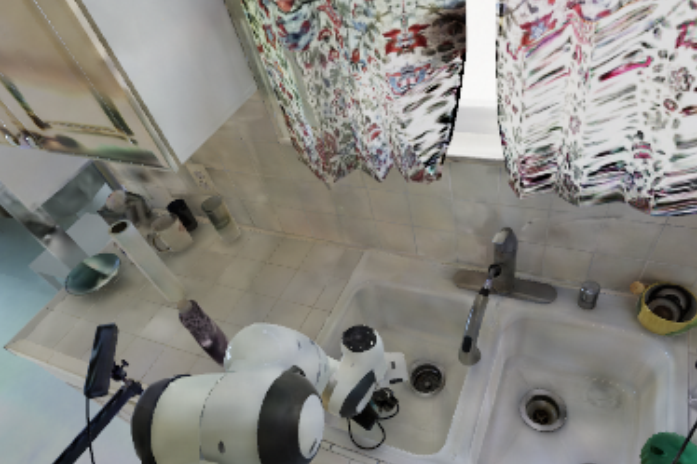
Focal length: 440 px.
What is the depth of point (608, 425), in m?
1.094
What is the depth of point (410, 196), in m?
1.098
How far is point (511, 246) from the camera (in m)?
1.006
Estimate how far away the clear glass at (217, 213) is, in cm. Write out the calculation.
Physical size ≈ 14.3 cm
Opposite edges: (208, 199), (234, 239)
Size in the image = √((234 − 208)² + (239 − 199)²) = 48 px
Distance = focal length × physical size / size in the image = 440 × 14.3 / 48 = 131.1 cm
